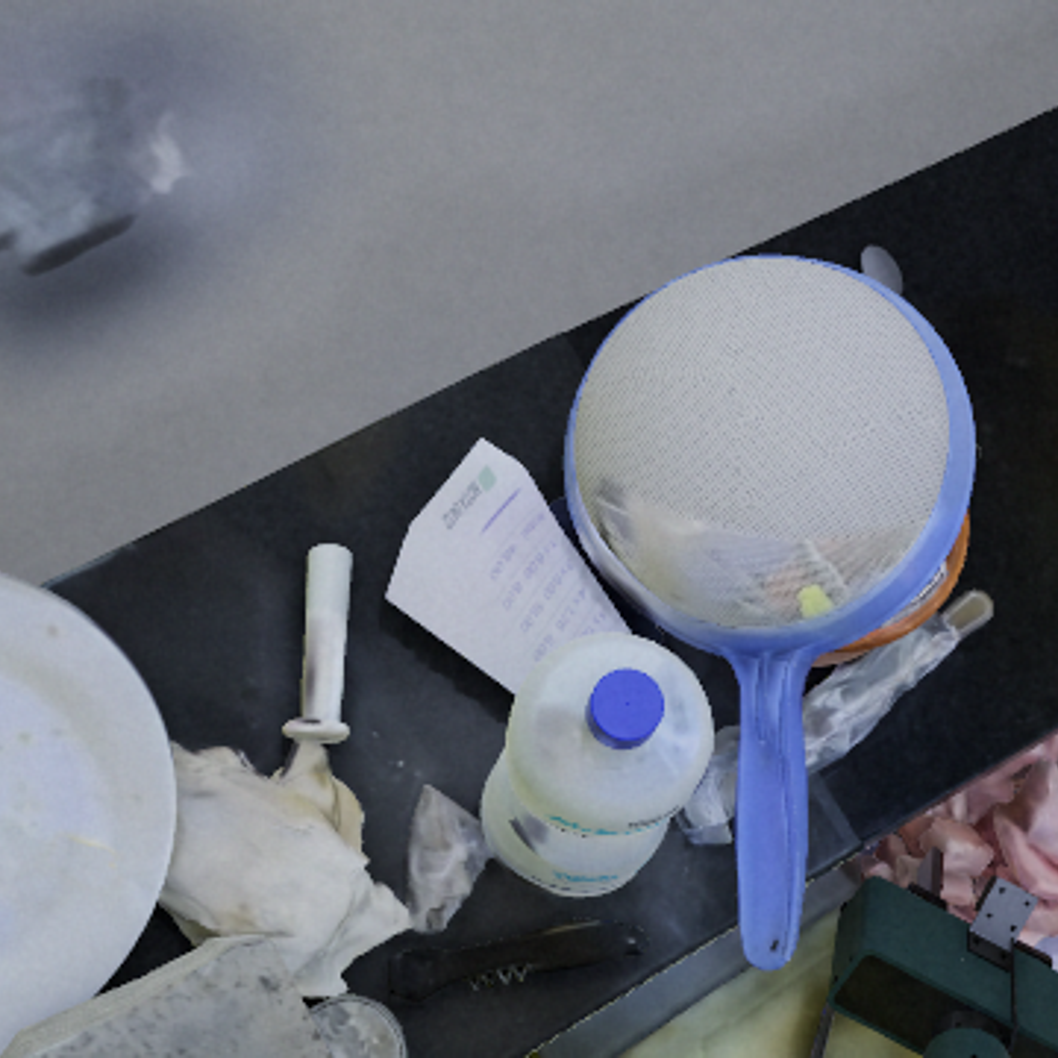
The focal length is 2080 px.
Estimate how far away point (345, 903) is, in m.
1.043
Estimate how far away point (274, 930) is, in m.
1.030
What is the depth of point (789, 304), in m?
1.037
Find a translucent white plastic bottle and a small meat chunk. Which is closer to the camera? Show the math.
Translucent white plastic bottle: pixel (595, 824), depth ~ 90.5 cm
Small meat chunk: pixel (974, 850), depth ~ 129.0 cm
Depths: 90.5 < 129.0
Answer: translucent white plastic bottle
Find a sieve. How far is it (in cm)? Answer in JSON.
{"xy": [756, 380], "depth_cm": 101.9}
